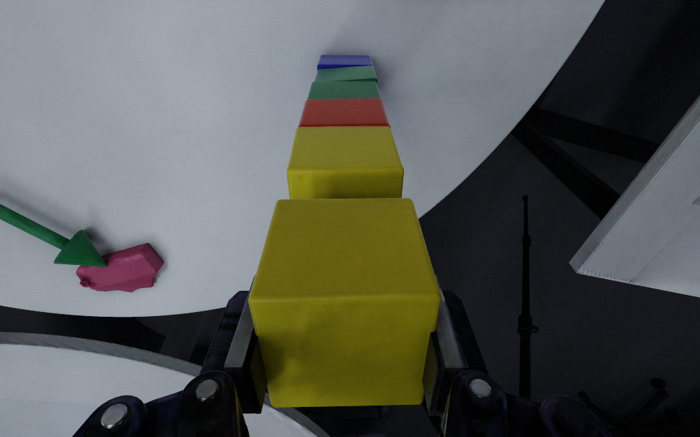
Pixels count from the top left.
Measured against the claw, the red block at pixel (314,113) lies left.
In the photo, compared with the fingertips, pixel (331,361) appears lower.
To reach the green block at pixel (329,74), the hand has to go left.
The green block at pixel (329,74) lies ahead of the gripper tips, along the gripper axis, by 22 cm.
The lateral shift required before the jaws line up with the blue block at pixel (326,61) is 2 cm to the left.
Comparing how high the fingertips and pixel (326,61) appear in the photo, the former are lower.
